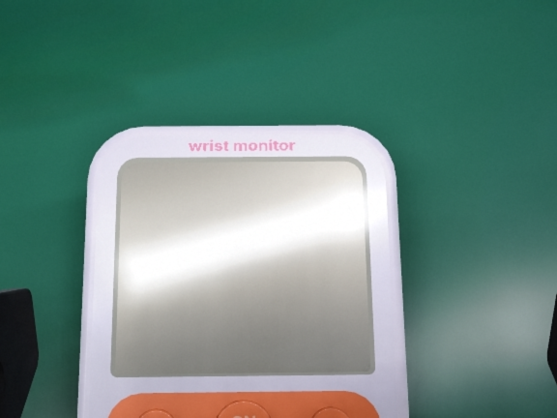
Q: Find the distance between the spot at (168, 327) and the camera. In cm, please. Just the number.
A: 13.6
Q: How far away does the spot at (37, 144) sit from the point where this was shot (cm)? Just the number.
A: 17.7
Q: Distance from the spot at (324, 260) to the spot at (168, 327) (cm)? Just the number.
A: 3.6
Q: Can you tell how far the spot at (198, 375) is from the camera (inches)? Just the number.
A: 5.3
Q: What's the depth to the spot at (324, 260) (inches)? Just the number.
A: 5.5
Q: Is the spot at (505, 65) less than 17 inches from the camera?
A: Yes.
